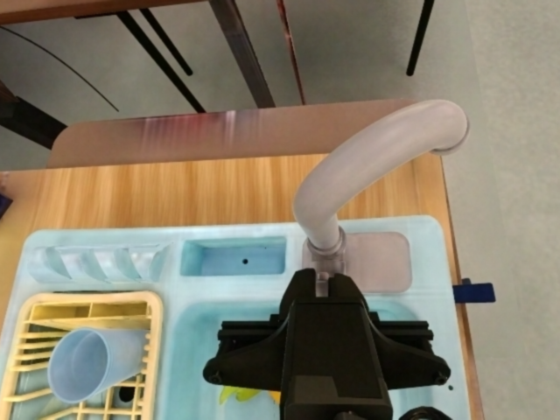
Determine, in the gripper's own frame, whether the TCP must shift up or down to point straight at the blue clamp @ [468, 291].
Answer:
down
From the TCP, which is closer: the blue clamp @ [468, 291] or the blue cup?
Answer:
blue clamp
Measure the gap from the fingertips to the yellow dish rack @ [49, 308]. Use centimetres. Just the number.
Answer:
26.9
